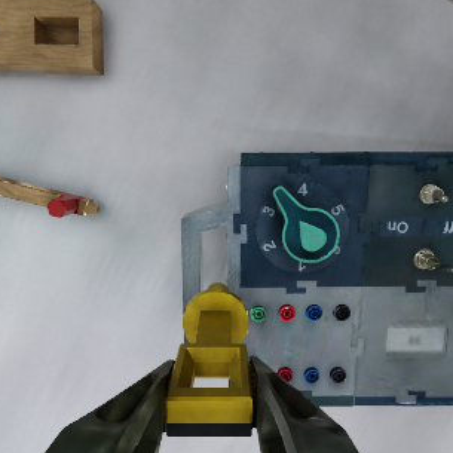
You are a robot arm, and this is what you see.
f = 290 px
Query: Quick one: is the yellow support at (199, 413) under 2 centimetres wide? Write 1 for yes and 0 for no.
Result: 0
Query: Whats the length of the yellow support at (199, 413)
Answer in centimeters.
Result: 8.1
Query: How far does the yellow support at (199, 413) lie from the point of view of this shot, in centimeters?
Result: 11.9
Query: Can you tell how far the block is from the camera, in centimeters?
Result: 29.0
